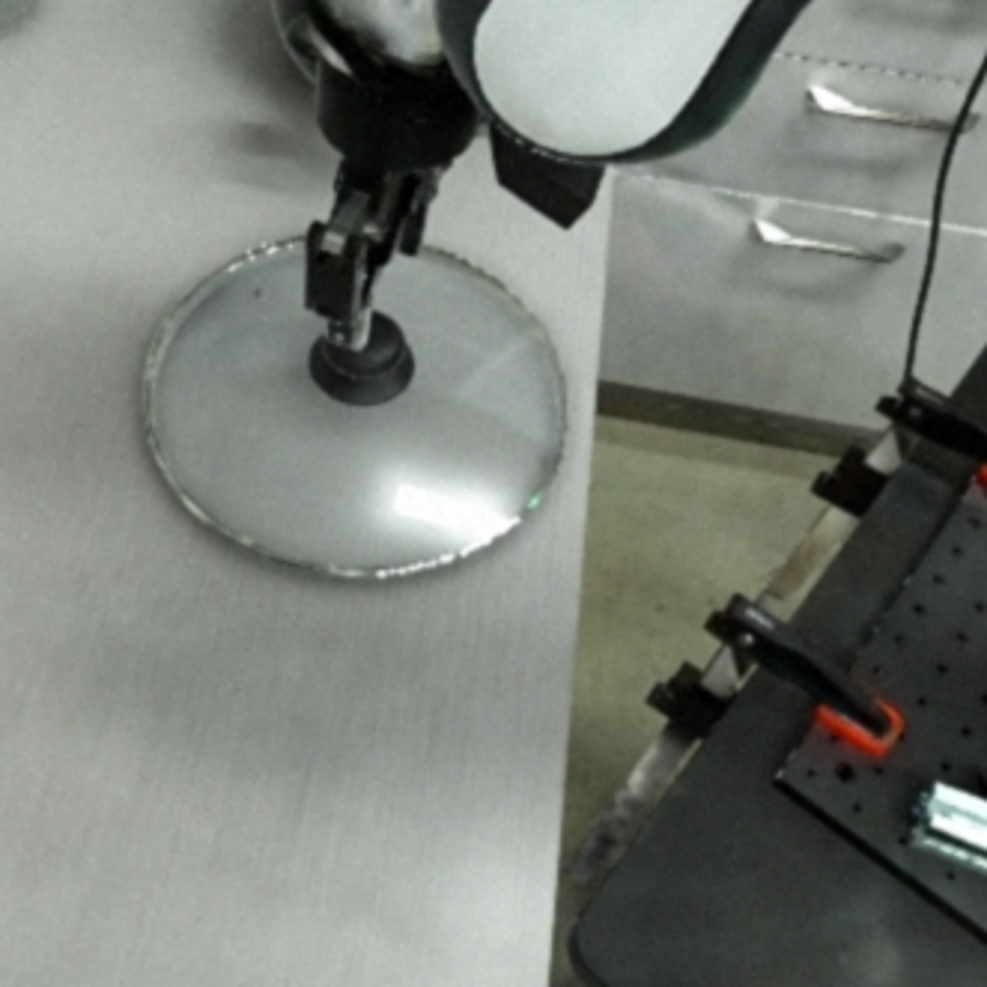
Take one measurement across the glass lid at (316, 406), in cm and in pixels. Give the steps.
Real size ≈ 24.3 cm
Edge pixels: (143, 398), (569, 419)
Apparent size = √((569 - 143)² + (419 - 398)²) = 427 px
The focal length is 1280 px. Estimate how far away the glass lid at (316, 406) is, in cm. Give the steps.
Distance = focal length × real size / apparent size = 1280 × 24.3 / 427 = 72.8 cm
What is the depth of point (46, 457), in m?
0.715
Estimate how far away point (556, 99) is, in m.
0.375
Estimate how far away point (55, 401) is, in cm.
73.8
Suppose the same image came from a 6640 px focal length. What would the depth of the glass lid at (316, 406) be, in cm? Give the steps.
Distance = focal length × real size / apparent size = 6640 × 24.3 / 427 = 377.9 cm
